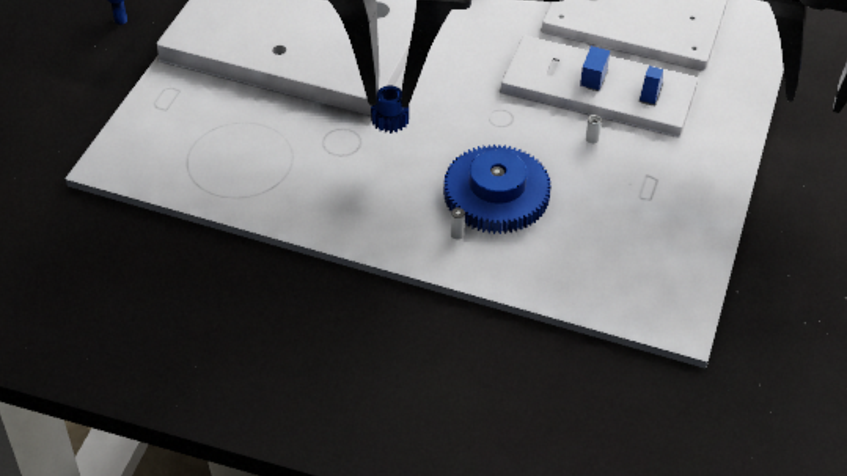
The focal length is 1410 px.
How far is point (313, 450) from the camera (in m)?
0.707
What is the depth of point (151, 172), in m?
0.831
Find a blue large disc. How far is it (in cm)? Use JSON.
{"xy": [489, 200], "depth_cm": 80.8}
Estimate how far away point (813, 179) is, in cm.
85.3
